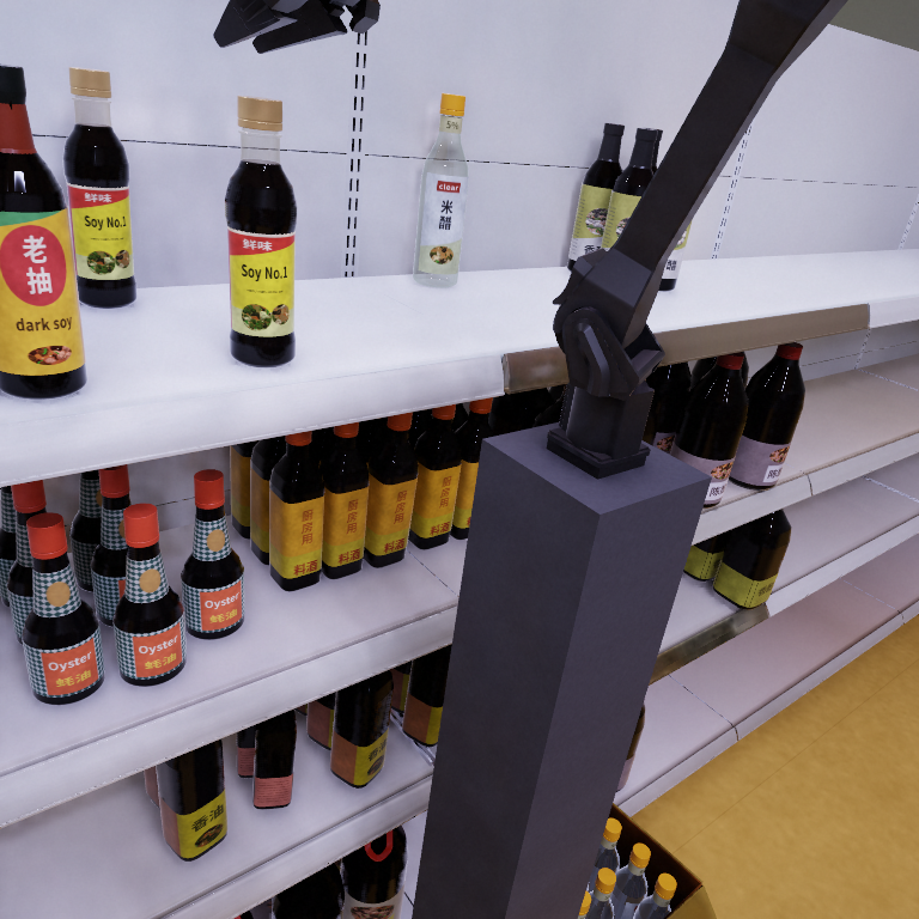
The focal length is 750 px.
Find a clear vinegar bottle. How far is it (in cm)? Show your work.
Pixel: (430, 271)
Endpoints: (433, 287), (452, 116)
Apparent size = √((452 - 433)² + (287 - 116)²) = 172 px
Real size ≈ 22.8 cm
Distance = focal length × real size / apparent size = 750 × 22.8 / 172 = 99.4 cm
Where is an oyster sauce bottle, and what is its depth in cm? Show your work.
Pixel: (218, 600)
Endpoints: (180, 574), (243, 571)
Apparent size = √((243 - 180)² + (574 - 571)²) = 63 px
Real size ≈ 7.0 cm
Distance = focal length × real size / apparent size = 750 × 7.0 / 63 = 83.3 cm
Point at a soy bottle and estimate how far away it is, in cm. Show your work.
Pixel: (251, 204)
Endpoints: (260, 130), (260, 368)
Apparent size = 368 - 130 = 238 px
Real size ≈ 21.0 cm
Distance = focal length × real size / apparent size = 750 × 21.0 / 238 = 66.2 cm
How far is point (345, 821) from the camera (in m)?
1.07
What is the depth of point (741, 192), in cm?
157.9
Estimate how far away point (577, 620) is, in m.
0.60
